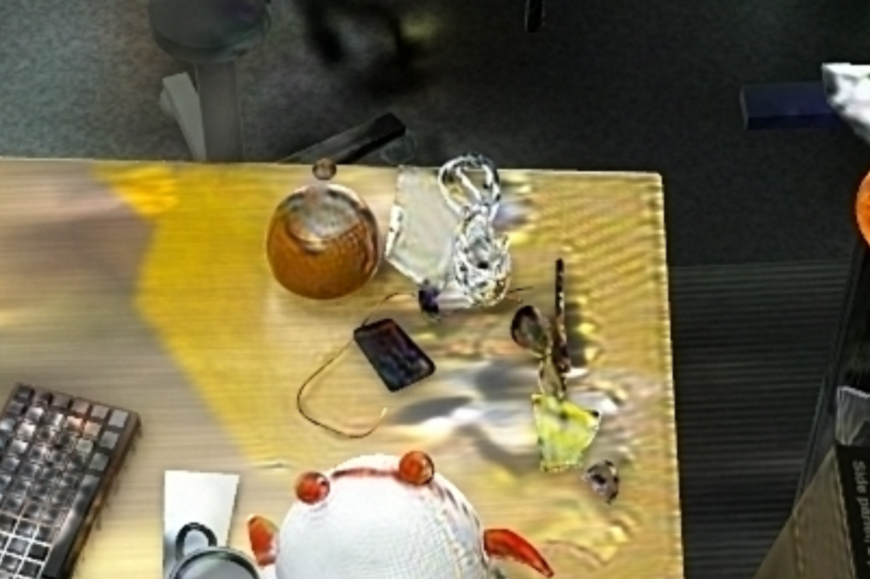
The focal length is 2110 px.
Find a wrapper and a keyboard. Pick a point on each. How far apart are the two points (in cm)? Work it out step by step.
Wrapper: at (565, 434), depth ≈ 190.1 cm
Keyboard: at (40, 445), depth ≈ 192.3 cm
Difference in the image plane ≈ 47.4 cm
Depth difference = 192.3 − 190.1 = 2.2 cm
Distance = √(difference in the image plane² + depth difference²) = √(47.4² + 2.2²) = 47.5 cm
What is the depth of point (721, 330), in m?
2.92
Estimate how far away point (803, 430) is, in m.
2.81
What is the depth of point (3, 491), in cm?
189.4
